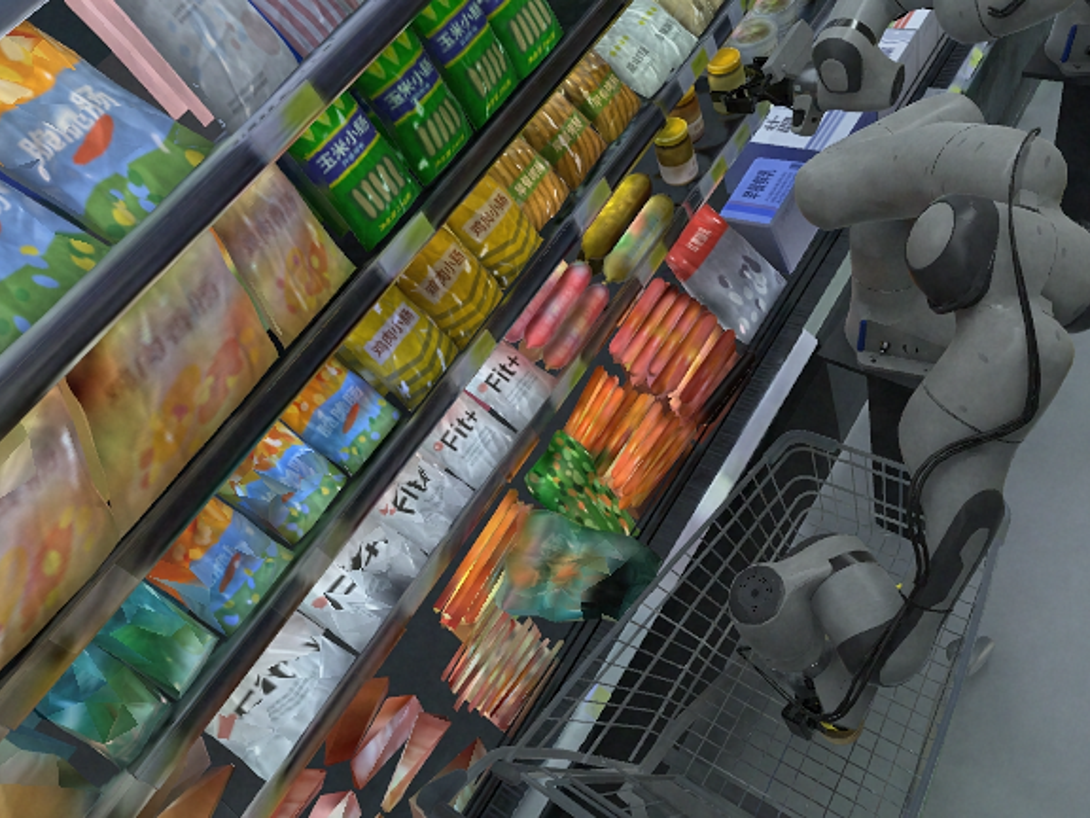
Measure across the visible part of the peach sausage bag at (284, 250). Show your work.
Physical span ≈ 11.2 cm
Edge pixels: (244, 282), (319, 224)
Span in pixels = √((319 - 244)² + (282 - 224)²) = 95 px
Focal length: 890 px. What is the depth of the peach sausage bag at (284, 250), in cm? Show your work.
Depth = focal length · physical span / span in pixels = 890 · 11.2 / 95 = 104.9 cm
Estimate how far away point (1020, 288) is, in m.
0.805
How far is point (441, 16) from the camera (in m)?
1.087
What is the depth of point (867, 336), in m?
1.369
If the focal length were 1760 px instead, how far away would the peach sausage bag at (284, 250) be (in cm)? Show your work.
Depth = focal length · physical span / span in pixels = 1760 · 11.2 / 95 = 207.5 cm
